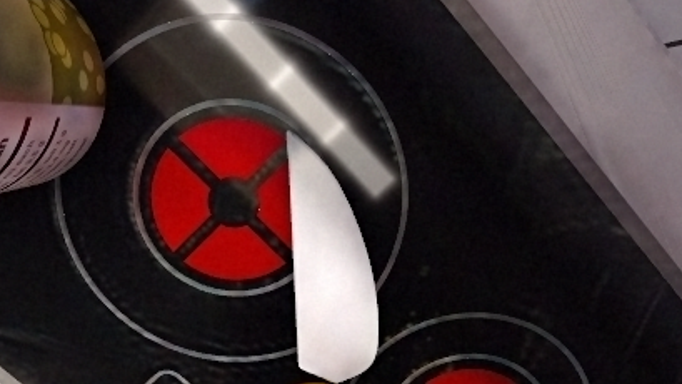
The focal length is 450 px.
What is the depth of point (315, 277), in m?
0.137
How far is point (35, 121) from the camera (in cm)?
9.9
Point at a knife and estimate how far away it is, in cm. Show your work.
Location: (334, 301)
Opposite edges: (329, 168), (340, 382)
Size in pixels = sqrt((340 - 329)^2 + (382 - 168)^2) = 214 px
Real size ≈ 6.8 cm
Distance = focal length * real size / size in pixels = 450 * 6.8 / 214 = 14.3 cm
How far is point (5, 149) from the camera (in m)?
0.094
